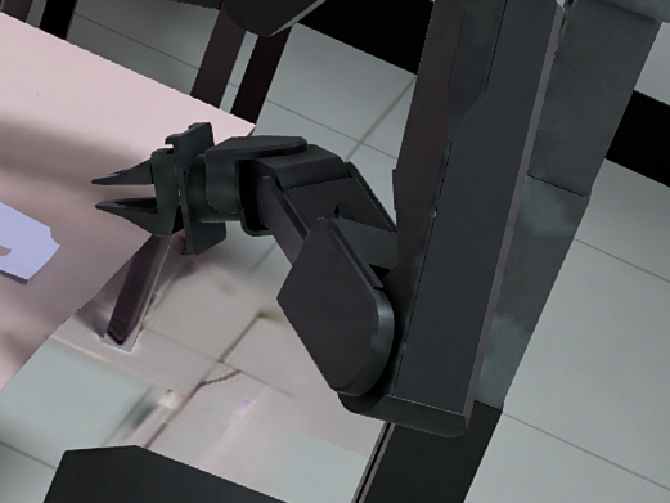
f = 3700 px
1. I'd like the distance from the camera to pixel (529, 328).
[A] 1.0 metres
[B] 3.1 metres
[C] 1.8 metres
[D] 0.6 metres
B
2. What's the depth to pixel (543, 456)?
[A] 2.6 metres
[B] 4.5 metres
B
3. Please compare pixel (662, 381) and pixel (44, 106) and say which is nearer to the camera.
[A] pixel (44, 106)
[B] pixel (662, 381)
A
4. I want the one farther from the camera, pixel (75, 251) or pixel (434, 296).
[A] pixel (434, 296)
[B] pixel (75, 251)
B
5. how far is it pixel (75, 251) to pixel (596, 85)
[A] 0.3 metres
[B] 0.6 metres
B
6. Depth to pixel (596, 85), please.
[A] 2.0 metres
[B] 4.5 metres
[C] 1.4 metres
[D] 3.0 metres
D
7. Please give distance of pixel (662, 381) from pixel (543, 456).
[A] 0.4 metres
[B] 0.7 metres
A
